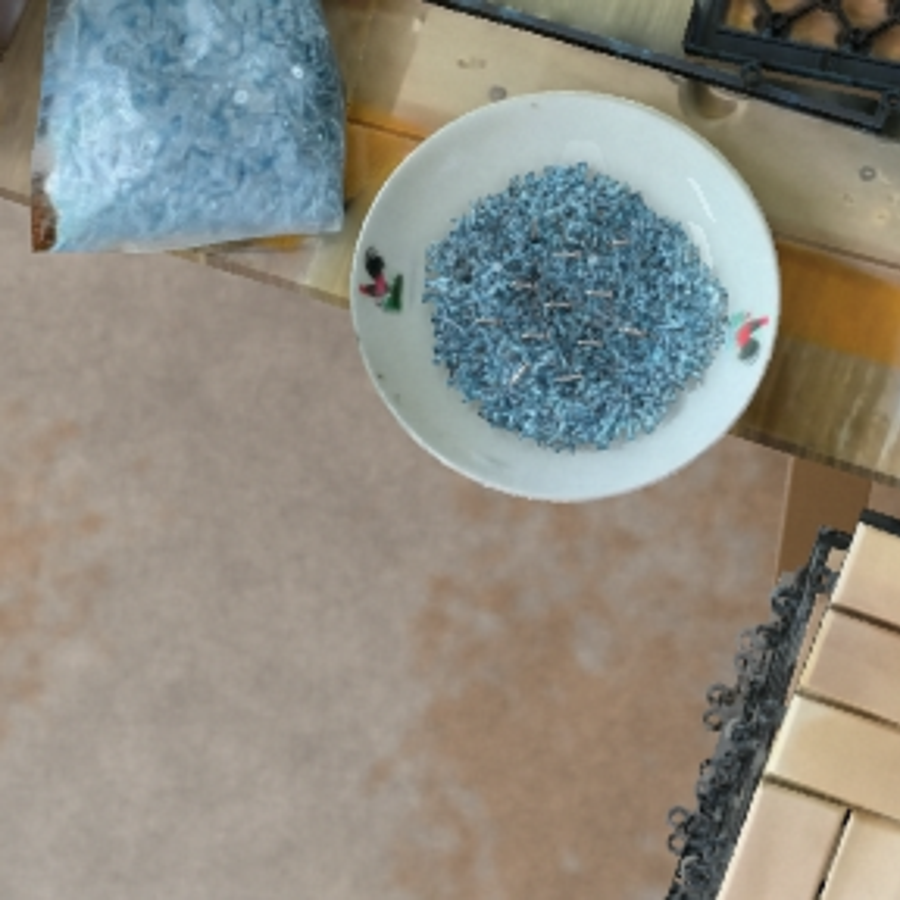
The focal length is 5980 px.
how wide would u say the white bowl @ (382, 304) is
Edge to edge, the white bowl @ (382, 304) spans 0.22 m.
I want to know how far the white bowl @ (382, 304) is from the camera.
In this image, the depth of the white bowl @ (382, 304) is roughly 3.12 m.
